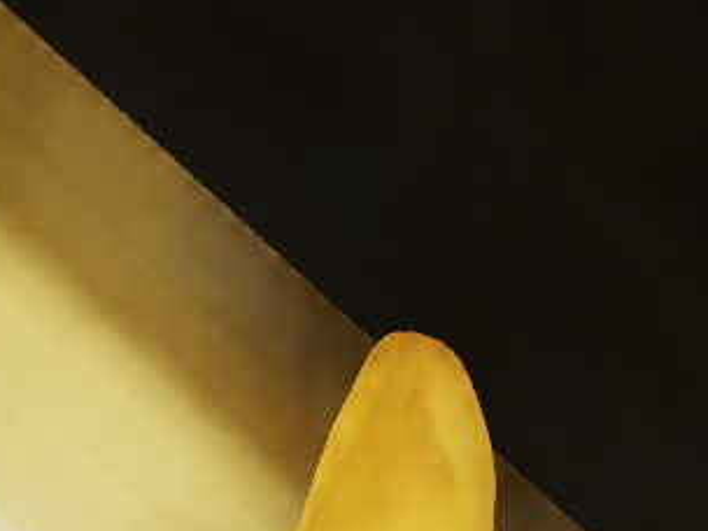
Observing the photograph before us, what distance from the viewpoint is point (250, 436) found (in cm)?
17.5

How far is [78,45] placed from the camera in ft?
0.629

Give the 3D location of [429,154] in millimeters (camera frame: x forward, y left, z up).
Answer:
(153, -14, 20)

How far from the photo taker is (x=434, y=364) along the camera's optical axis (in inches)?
3.65

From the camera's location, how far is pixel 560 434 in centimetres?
18.2

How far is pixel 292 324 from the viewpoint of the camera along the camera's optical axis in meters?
0.192

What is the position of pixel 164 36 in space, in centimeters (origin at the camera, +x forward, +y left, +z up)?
(17.3, 4.0, 4.8)

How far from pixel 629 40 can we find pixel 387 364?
61 millimetres

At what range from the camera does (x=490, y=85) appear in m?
0.136

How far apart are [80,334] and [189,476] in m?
0.039

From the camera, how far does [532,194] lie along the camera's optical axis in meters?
0.145

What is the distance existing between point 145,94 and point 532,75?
9.6 cm

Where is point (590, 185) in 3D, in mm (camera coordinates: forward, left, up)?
(138, -39, 13)

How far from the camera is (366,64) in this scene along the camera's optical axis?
148 millimetres

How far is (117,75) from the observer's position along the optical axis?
19.1 centimetres
